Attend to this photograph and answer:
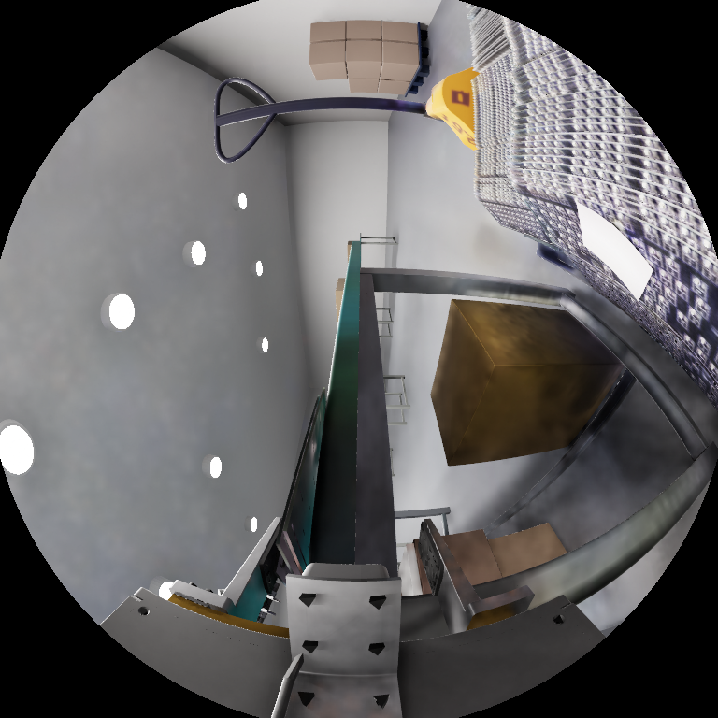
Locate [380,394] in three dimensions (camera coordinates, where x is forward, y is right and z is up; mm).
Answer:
(293, 24, -40)

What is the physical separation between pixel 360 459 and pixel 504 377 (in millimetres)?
377

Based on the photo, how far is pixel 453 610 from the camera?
0.065 m

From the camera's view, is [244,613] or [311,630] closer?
[311,630]

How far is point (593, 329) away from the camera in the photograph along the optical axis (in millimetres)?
513

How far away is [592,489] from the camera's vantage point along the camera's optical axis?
497 mm

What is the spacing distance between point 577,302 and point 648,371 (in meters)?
0.335

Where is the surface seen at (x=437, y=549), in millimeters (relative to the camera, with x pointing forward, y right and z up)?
(100, 40, -95)

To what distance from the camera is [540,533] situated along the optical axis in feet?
2.048

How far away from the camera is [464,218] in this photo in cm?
154.6

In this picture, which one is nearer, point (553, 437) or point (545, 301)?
point (553, 437)

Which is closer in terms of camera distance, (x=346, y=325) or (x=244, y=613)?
(x=244, y=613)

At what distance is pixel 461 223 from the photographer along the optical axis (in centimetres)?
161.1

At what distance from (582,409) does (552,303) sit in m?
0.354

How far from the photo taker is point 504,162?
0.374m

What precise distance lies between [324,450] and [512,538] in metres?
0.950

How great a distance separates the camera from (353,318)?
29.5cm
